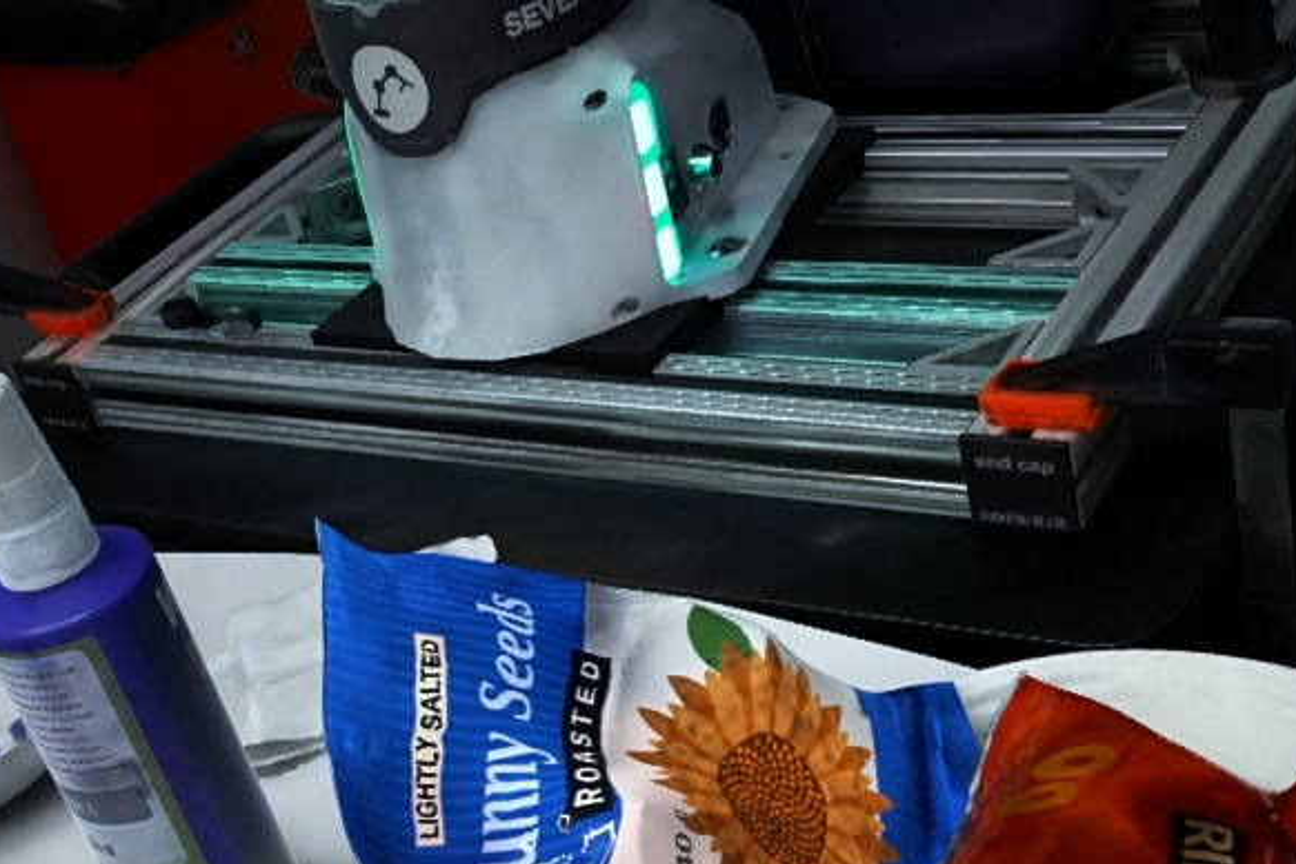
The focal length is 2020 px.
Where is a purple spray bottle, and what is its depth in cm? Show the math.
Location: (174, 847)
Endpoints: (60, 791), (226, 708)
Apparent size = √((226 − 60)² + (791 − 708)²) = 186 px
True size ≈ 4.9 cm
Distance = focal length × true size / apparent size = 2020 × 4.9 / 186 = 53.2 cm
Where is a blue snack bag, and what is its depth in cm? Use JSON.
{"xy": [516, 838], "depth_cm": 48.1}
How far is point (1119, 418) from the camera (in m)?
0.691
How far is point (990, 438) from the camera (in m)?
0.654
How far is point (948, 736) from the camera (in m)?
0.570
